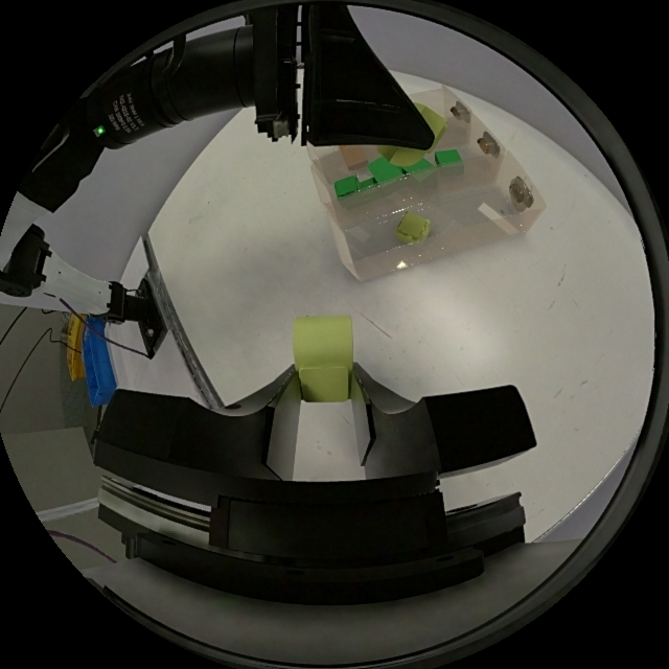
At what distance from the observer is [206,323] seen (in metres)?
0.385

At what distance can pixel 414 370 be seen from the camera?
0.851ft

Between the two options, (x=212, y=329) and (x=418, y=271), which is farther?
(x=212, y=329)

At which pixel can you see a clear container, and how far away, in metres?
(499, 199), 0.223 metres

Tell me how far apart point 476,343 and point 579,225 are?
0.798ft

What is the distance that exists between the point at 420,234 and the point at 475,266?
7.4cm

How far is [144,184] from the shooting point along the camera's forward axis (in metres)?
0.447

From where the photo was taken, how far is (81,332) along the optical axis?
0.868 m

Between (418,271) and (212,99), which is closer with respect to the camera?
(212,99)

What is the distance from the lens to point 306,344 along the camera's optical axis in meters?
0.126

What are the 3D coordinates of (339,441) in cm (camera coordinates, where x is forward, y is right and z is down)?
(28.6, 0.6, 13.7)

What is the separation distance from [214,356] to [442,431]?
0.407 metres

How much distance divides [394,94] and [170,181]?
75.9 centimetres

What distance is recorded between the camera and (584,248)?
17.7 cm

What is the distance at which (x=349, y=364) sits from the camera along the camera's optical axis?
5.10 inches

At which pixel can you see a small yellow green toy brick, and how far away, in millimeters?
(411, 232), 242 millimeters

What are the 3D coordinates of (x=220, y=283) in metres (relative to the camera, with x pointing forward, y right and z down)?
(0.378, -0.198, -0.088)

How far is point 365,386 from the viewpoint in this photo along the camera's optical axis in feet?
0.320

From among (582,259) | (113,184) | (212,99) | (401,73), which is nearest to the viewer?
(212,99)
